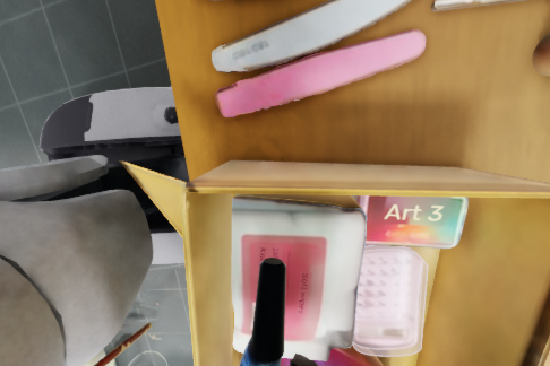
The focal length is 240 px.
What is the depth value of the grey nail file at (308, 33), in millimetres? 200 millimeters
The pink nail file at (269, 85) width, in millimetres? 32 millimeters
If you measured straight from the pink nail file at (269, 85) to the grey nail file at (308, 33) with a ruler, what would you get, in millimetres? 51 millimeters
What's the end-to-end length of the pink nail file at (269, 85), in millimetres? 181 millimeters
